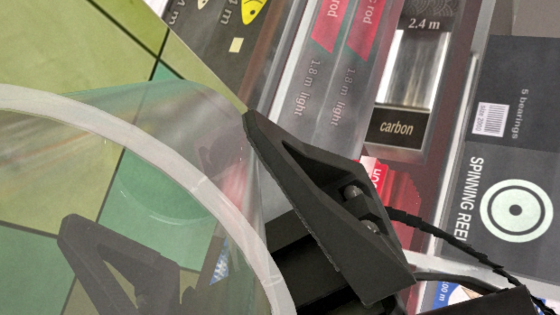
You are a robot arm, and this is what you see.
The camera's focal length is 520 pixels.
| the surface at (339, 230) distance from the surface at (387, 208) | 6in. |
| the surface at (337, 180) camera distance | 9in. |
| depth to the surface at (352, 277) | 7in. |
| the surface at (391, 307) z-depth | 8in. |
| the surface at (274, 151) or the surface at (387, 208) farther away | The surface at (387, 208). |
